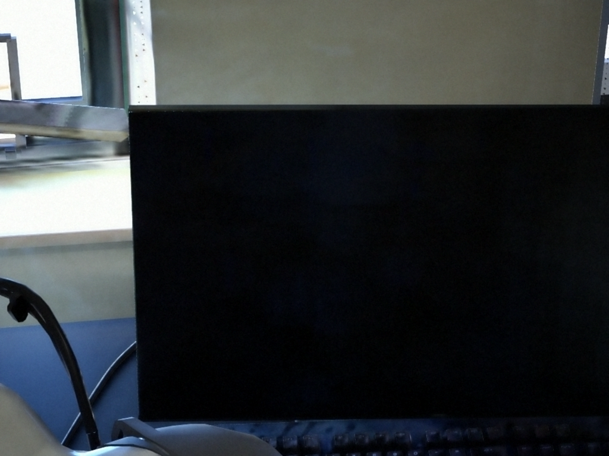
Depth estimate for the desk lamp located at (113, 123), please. 1.51 m
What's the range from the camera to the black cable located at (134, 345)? 1.79 m
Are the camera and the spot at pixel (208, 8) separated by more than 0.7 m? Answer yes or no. yes
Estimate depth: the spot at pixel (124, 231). 1.89 m
